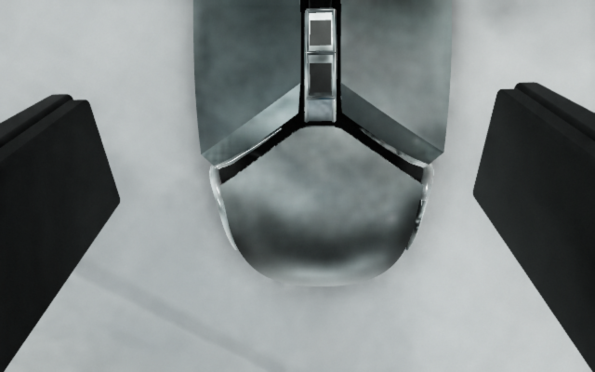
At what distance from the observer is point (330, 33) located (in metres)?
0.088

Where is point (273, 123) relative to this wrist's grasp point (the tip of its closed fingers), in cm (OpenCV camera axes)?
(-0.5, -0.8, 2.1)

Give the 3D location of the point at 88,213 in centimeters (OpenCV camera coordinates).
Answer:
(-3.7, 0.5, 7.0)

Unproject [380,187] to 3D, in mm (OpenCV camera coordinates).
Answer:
(21, 0, 99)

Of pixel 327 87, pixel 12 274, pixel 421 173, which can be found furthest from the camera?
pixel 421 173

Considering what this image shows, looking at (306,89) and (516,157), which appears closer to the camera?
(516,157)

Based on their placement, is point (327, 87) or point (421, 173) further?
point (421, 173)

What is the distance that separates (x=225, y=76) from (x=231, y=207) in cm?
3.4

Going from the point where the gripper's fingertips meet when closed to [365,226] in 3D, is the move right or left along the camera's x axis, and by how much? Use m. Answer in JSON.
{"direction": "right", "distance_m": 0.019}

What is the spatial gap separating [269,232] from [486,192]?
5.6cm

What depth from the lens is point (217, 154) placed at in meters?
0.102

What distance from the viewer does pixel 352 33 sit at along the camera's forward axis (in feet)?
0.291

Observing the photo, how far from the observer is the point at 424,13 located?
0.092 metres

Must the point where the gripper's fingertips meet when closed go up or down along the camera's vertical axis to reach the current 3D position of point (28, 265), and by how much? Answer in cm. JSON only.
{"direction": "down", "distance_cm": 1.8}

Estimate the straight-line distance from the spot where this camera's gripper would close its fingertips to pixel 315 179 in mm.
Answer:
23

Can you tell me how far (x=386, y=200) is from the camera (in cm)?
10.1

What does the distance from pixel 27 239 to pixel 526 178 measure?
73mm

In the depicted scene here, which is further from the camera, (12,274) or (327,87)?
(327,87)

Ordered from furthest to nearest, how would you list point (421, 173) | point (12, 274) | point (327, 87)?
point (421, 173) > point (327, 87) > point (12, 274)

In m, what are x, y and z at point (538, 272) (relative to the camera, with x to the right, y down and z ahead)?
(0.036, 0.013, 0.058)

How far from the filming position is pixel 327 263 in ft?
0.374

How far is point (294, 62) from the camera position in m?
0.090

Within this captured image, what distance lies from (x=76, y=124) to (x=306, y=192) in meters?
0.053

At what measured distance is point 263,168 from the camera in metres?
0.099

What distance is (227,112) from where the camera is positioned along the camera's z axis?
96 millimetres

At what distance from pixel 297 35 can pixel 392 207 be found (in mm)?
49

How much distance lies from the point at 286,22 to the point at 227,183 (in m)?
0.042
